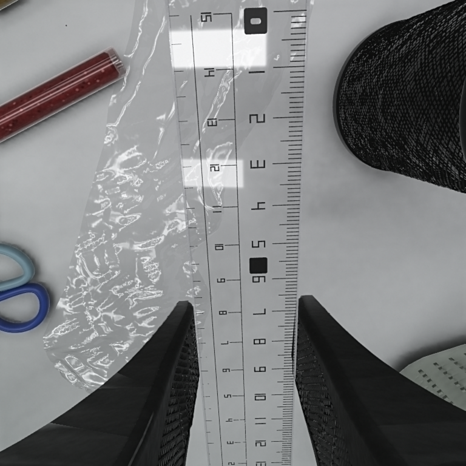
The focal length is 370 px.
Centering the claw on the red glitter glue tube at pixel (x=63, y=93) means moving it 0.085 metres to the left and 0.064 metres up.
In this image, the blue scissors at pixel (x=16, y=284) sit on the gripper's left.
The forward distance from the fingertips along the tool axis to the blue scissors at pixel (x=16, y=284) is 0.092 metres.
The forward offset of the red glitter glue tube at pixel (x=63, y=93) from the gripper's fingertips along the gripper's axis is 0.097 metres.
